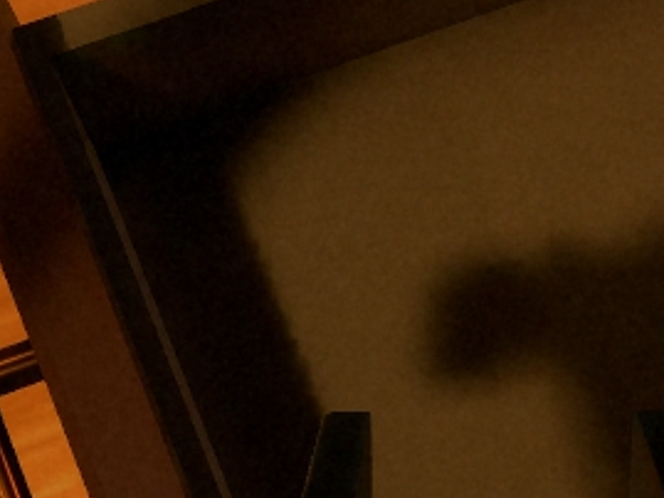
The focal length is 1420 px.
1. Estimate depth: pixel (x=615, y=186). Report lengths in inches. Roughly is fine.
18 inches
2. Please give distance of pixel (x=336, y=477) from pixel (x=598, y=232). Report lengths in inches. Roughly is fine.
12 inches
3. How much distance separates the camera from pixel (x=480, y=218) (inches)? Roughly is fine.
18 inches
